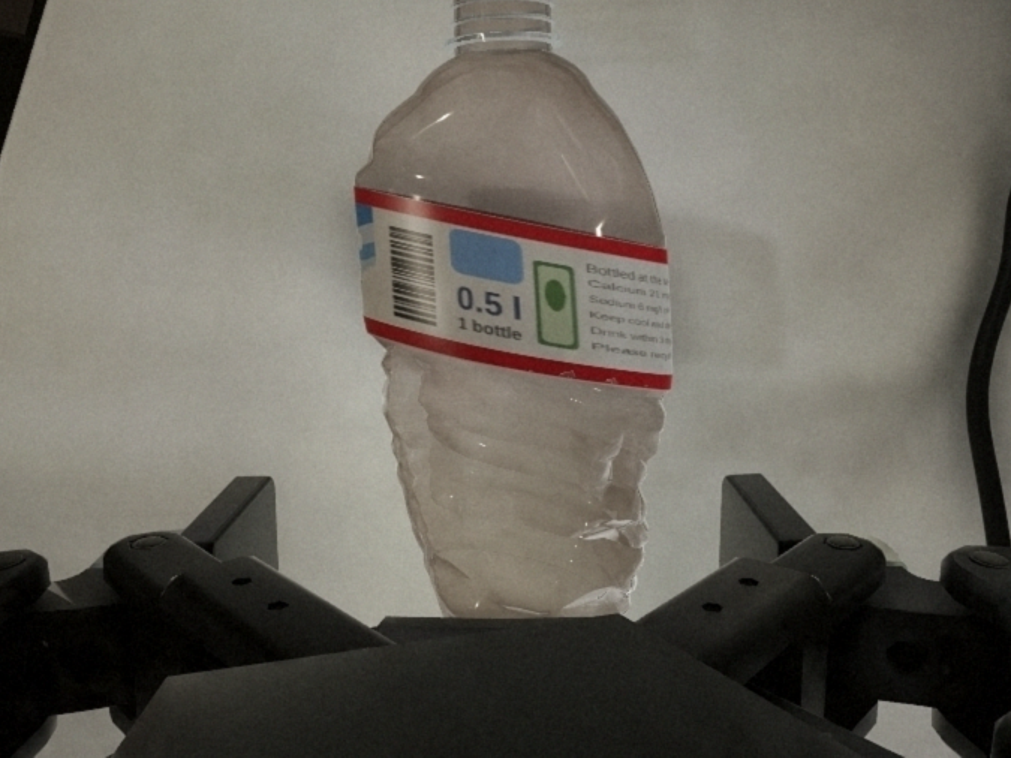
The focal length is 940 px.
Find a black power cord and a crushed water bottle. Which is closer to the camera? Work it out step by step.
Black power cord: at (978, 385), depth ≈ 26.9 cm
Crushed water bottle: at (530, 289), depth ≈ 22.6 cm
Comparison: 22.6 < 26.9
Closer to the camera: crushed water bottle
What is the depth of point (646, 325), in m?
0.235
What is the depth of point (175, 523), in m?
0.289
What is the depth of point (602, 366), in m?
0.230
